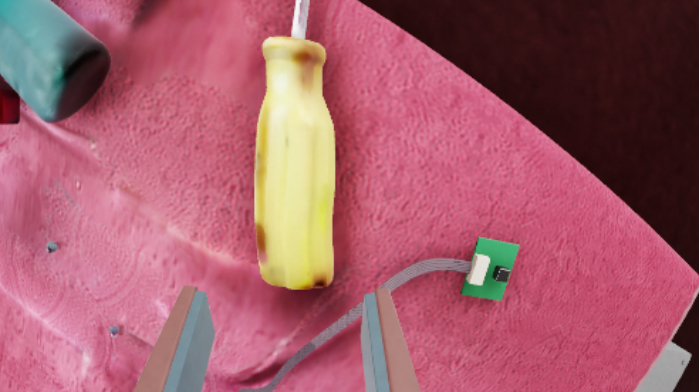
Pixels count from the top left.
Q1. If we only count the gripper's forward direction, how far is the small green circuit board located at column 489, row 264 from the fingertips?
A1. approximately 4.0 centimetres

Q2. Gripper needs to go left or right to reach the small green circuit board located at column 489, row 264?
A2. right

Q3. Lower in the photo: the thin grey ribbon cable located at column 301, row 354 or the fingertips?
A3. the thin grey ribbon cable located at column 301, row 354

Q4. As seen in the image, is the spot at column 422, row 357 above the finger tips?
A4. no

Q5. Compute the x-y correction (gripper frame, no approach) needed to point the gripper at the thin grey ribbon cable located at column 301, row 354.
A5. 0.3 centimetres right, 5.0 centimetres down

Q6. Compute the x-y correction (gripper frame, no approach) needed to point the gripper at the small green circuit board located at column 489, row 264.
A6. 8.2 centimetres right, 1.7 centimetres down

